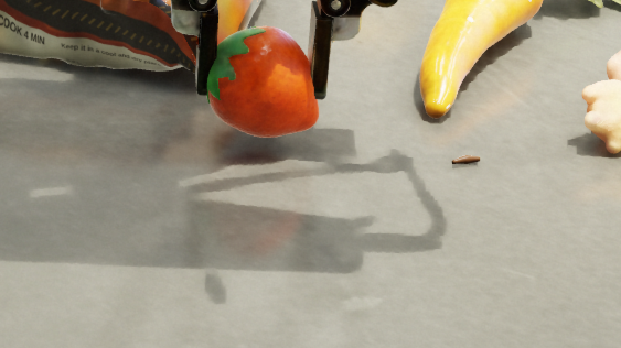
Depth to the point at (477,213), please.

about 84.7 cm

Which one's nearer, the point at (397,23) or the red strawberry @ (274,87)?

the red strawberry @ (274,87)

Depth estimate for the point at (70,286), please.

about 76.7 cm

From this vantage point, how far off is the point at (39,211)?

about 81.8 cm

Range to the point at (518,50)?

about 100.6 cm

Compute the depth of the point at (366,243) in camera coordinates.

about 81.6 cm

